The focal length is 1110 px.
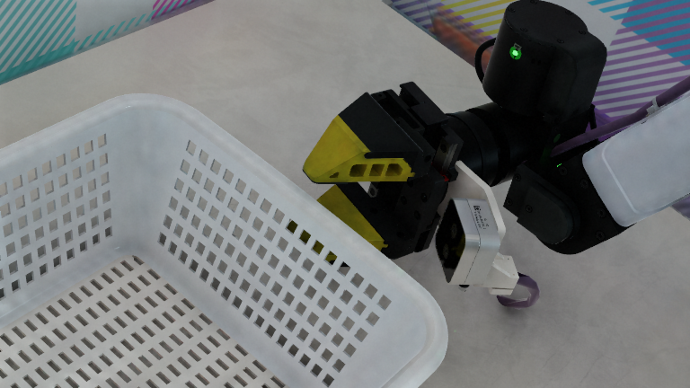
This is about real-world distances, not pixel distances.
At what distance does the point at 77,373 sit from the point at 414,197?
0.238 metres

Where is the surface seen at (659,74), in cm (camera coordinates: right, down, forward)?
(28.1, -10.6, 99.2)

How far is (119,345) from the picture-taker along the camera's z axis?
69.2 cm

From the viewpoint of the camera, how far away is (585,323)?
0.818 meters

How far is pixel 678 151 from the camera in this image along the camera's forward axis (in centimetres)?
66.5

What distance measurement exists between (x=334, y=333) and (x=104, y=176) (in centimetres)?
22.6

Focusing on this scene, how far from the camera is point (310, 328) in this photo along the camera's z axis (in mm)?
690

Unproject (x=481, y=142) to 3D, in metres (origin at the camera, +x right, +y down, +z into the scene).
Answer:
(0.090, -0.034, 0.739)

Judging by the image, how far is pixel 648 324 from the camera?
0.834m

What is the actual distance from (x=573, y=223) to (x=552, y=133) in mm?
61

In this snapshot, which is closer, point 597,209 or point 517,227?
point 597,209

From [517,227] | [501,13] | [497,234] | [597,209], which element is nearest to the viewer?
[497,234]

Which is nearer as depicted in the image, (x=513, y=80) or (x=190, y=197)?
(x=513, y=80)

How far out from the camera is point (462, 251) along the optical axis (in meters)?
0.666

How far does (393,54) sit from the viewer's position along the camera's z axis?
100.1 centimetres

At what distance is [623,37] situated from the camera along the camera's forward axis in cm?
99.9

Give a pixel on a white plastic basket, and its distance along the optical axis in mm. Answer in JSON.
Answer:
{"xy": [137, 214], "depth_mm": 739}

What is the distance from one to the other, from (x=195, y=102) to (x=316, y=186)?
122 millimetres
